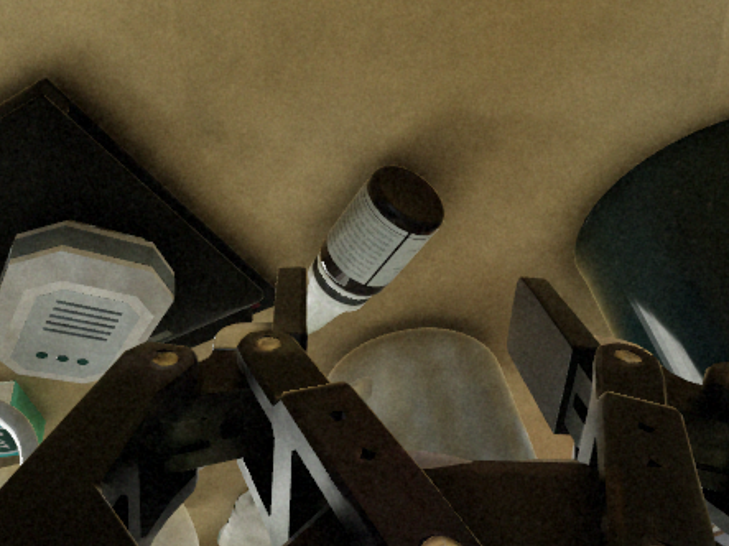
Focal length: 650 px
Q1. How would you describe where the white octagonal box at pixel (86, 316) is, relative to the fingers, on all three gripper axes?
A1. For the jaws to reach the white octagonal box at pixel (86, 316), they need to travel 87mm to the left, 9mm down and 9mm forward.

Q2. The small dropper bottle at pixel (346, 252) is to the right of the end effector, true? Yes or no?
A2. No

Q3. How far forward until the jaws are level with the small dropper bottle at pixel (346, 252)?
A3. Counting only the direction the gripper points, the small dropper bottle at pixel (346, 252) is ahead of the jaw tips by 33mm.

